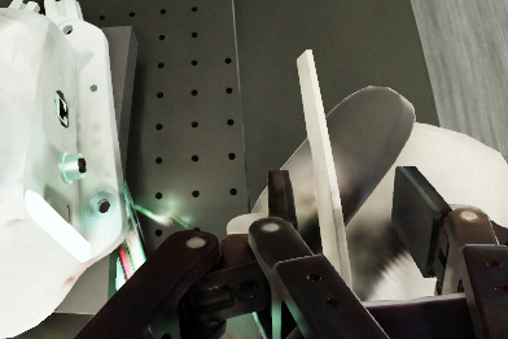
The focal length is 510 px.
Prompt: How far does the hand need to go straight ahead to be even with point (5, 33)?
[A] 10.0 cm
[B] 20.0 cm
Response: [A]

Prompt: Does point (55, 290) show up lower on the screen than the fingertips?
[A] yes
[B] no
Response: [A]

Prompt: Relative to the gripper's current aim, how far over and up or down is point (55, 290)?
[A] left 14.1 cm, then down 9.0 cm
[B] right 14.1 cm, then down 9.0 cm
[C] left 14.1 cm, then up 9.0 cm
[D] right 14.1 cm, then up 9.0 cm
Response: [A]

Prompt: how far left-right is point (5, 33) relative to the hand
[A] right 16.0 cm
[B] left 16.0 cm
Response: [B]

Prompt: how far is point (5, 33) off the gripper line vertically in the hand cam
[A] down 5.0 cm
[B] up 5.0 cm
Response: [B]

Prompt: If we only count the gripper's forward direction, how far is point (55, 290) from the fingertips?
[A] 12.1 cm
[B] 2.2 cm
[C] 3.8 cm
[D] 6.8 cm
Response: [D]

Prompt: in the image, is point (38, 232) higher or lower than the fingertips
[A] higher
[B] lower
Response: [B]

